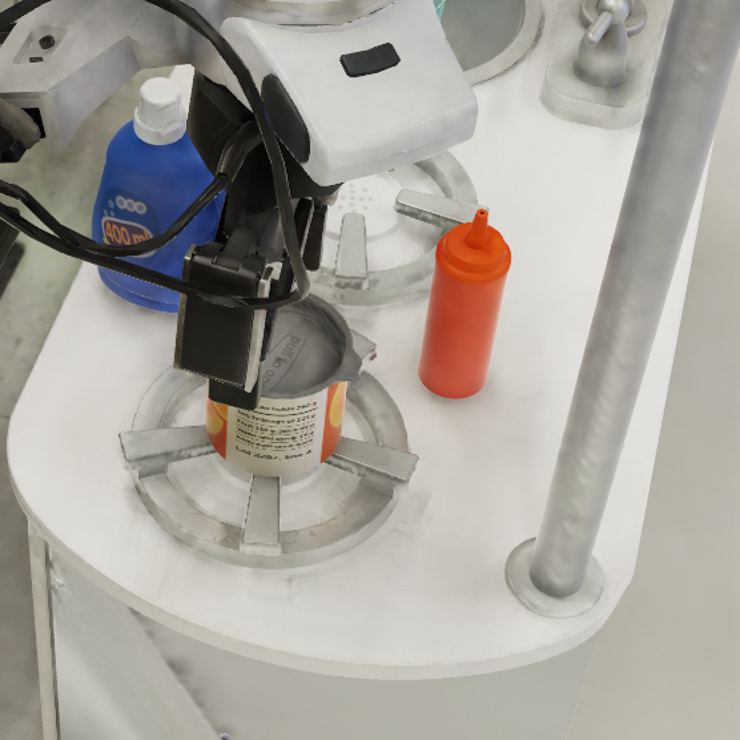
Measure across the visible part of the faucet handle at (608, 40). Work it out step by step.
Physical size ≈ 2.5 cm
Opposite edges: (584, 33), (627, 47)
Size in the image = √((627 - 584)² + (47 - 33)²) = 45 px
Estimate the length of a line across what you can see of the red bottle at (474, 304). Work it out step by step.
Physical size ≈ 3.4 cm
Opposite edges: (428, 297), (500, 309)
Size in the image = √((500 - 428)² + (309 - 297)²) = 73 px
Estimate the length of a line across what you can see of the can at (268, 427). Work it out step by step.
Physical size ≈ 6.2 cm
Opposite edges: (206, 426), (341, 430)
Size in the image = √((341 - 206)² + (430 - 426)²) = 135 px
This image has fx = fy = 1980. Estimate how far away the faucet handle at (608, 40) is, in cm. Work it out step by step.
Distance from the camera = focal length · physical size / size in the image = 1980 · 2.5 / 45 = 110.0 cm
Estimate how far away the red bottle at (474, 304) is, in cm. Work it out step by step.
Distance from the camera = focal length · physical size / size in the image = 1980 · 3.4 / 73 = 92.2 cm
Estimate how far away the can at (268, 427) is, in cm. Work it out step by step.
Distance from the camera = focal length · physical size / size in the image = 1980 · 6.2 / 135 = 90.9 cm
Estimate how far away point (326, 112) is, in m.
0.679
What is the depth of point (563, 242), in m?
1.038
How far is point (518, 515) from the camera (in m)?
0.919
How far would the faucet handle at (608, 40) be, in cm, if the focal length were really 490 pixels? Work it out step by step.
Distance from the camera = focal length · physical size / size in the image = 490 · 2.5 / 45 = 27.2 cm
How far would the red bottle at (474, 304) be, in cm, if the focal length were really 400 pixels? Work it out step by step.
Distance from the camera = focal length · physical size / size in the image = 400 · 3.4 / 73 = 18.6 cm
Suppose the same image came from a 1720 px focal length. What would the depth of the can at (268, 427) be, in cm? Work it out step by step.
Distance from the camera = focal length · physical size / size in the image = 1720 · 6.2 / 135 = 79.0 cm
